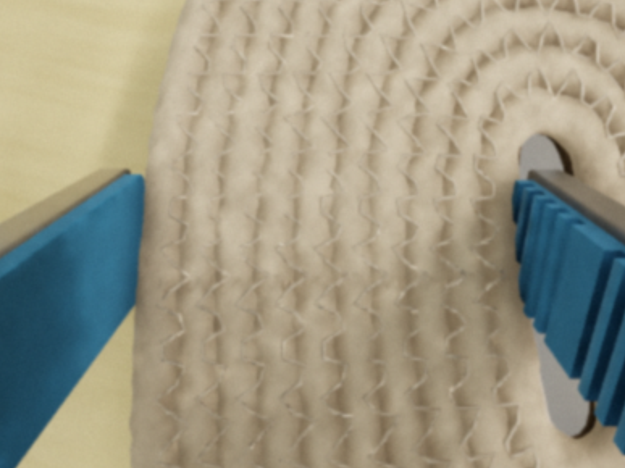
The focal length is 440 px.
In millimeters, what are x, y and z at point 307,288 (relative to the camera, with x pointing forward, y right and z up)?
(79, -1, -9)

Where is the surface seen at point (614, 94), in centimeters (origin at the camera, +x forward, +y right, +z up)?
(8.2, 5.8, 2.7)

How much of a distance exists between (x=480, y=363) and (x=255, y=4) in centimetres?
8.2

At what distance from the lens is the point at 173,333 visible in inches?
3.10

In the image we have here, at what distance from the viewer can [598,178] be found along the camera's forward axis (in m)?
0.080

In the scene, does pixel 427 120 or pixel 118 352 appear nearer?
pixel 427 120

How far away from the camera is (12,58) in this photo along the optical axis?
18.8cm

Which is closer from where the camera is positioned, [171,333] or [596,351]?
[596,351]

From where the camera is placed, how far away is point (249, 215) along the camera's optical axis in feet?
0.263

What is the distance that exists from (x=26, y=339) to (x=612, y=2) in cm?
11.5

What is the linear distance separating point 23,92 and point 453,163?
191 mm

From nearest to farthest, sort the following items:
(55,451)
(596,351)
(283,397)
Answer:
(596,351), (283,397), (55,451)

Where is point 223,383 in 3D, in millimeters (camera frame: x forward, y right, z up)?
(77, -15, -26)

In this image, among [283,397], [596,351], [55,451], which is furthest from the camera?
[55,451]

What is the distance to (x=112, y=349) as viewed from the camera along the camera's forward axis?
0.581 feet

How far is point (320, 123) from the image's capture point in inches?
3.25

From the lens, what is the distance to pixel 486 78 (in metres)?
0.083

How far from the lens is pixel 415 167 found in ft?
0.266

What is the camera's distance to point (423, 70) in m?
0.085

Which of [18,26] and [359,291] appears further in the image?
[18,26]

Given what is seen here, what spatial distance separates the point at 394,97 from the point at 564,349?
0.170 ft

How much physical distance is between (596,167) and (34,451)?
21.1 cm

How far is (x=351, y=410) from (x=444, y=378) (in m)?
0.017
